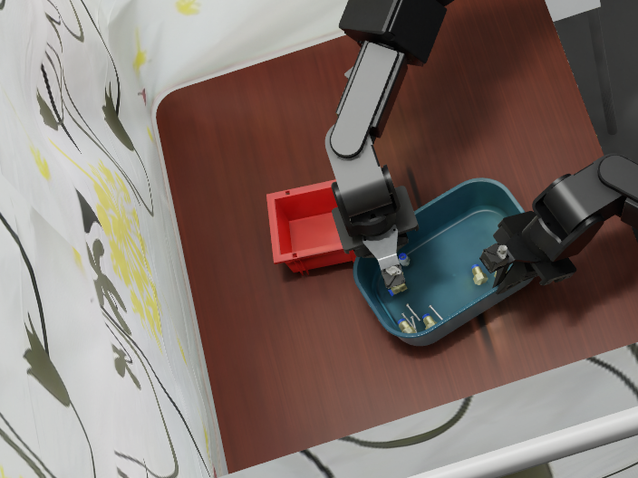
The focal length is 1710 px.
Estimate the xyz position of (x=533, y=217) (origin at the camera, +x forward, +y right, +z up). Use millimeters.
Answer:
(2248, 280, 28)

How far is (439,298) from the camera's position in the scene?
2.35m

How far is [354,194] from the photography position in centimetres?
212.8

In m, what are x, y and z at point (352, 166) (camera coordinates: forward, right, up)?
(2.133, 0.041, 0.091)

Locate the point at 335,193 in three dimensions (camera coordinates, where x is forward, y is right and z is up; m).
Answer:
(2.139, 0.021, 0.057)

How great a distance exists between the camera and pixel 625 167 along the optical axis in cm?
213.8

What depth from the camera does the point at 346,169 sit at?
213.3cm

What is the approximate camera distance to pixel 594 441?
1.22 m

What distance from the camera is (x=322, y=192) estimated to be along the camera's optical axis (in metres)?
2.41

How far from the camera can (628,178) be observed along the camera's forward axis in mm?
2132

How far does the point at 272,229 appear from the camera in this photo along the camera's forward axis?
2.39 m

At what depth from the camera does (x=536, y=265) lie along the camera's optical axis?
7.176ft

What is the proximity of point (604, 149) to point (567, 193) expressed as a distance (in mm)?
1116
